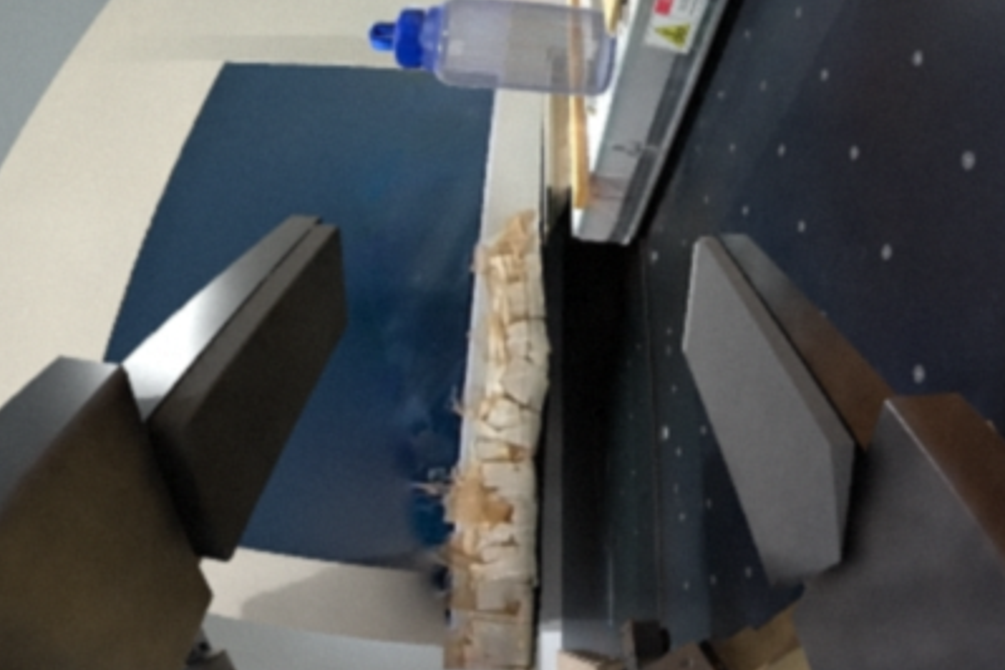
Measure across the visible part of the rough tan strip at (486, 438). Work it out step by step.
True size ≈ 11.2 cm
Edges: (453, 437), (546, 441)
Size in pixels = √((546 − 453)² + (441 − 437)²) = 93 px
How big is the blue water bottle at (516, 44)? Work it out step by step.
True size ≈ 20.3 cm
Edges: (423, 37), (616, 53)
Size in pixels = √((616 − 423)² + (53 − 37)²) = 194 px
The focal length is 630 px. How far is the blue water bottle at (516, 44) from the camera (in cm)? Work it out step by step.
Depth = focal length × true size ÷ size in pixels = 630 × 20.3 ÷ 194 = 65.9 cm
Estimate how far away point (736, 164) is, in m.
0.578
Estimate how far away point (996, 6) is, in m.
0.236
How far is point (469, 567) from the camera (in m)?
0.639
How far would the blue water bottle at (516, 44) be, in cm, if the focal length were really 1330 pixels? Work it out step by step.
Depth = focal length × true size ÷ size in pixels = 1330 × 20.3 ÷ 194 = 139.2 cm
